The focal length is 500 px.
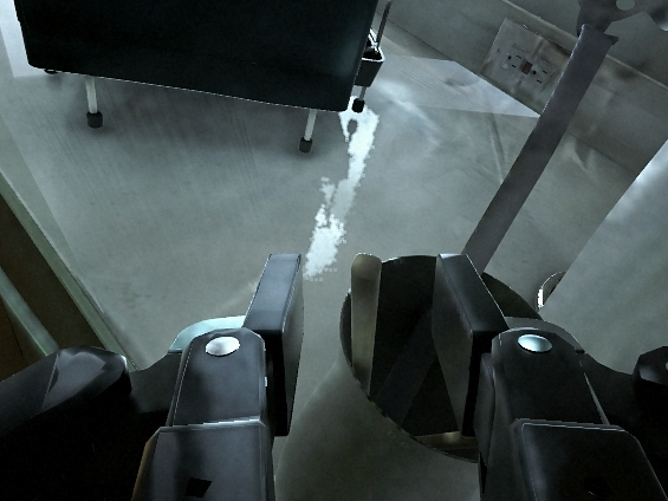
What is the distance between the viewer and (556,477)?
0.144 ft

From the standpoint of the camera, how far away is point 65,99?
0.478m

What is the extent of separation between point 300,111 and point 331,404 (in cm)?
43.9

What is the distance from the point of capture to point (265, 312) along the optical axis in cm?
8.7

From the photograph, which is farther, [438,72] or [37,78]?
[438,72]

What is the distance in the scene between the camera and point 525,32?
2.227ft

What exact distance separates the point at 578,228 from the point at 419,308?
391 millimetres

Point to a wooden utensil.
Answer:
[361,306]

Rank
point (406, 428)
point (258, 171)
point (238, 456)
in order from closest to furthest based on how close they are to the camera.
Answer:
point (238, 456) < point (406, 428) < point (258, 171)

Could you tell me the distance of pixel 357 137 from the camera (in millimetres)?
551

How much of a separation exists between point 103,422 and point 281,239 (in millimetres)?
347

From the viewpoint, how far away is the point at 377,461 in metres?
0.162

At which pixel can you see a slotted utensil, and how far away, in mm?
(479, 241), 186 mm

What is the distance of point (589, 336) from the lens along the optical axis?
340mm

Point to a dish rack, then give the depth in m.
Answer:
[373, 64], 0.518 m

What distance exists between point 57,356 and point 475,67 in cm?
78.8

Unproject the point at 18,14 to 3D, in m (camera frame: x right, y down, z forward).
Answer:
(-0.234, -0.175, 0.376)

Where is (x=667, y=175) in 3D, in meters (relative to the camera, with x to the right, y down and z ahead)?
(0.205, -0.046, 0.302)

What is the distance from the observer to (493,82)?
73.5 centimetres

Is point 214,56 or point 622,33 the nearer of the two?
point 214,56
